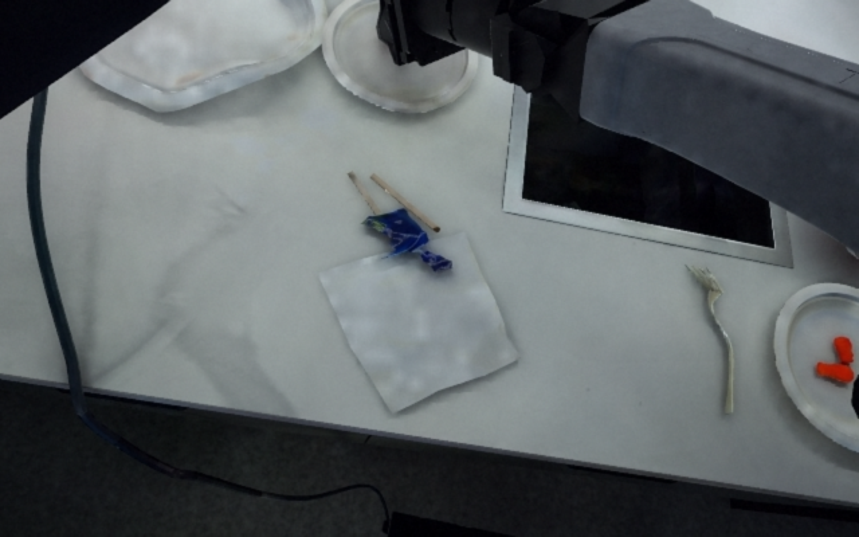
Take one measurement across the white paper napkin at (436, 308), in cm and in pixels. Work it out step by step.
Actual size ≈ 12.5 cm
Opposite edges: (350, 346), (488, 286)
Size in the image = √((488 − 350)² + (346 − 286)²) = 150 px
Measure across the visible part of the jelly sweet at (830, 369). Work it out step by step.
Actual size ≈ 3.3 cm
Opposite edges: (816, 366), (853, 375)
Size in the image = √((853 − 816)² + (375 − 366)²) = 38 px
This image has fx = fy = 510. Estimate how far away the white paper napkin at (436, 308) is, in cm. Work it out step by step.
Distance = focal length × actual size / size in the image = 510 × 12.5 / 150 = 42.5 cm
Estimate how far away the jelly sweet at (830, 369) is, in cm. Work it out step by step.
Distance = focal length × actual size / size in the image = 510 × 3.3 / 38 = 44.3 cm
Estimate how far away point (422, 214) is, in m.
0.451
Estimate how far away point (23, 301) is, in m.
0.380
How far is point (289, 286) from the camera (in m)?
0.413
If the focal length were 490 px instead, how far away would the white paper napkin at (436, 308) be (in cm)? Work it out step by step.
Distance = focal length × actual size / size in the image = 490 × 12.5 / 150 = 40.8 cm
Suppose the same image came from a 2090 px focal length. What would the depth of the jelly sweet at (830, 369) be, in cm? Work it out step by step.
Distance = focal length × actual size / size in the image = 2090 × 3.3 / 38 = 181.5 cm
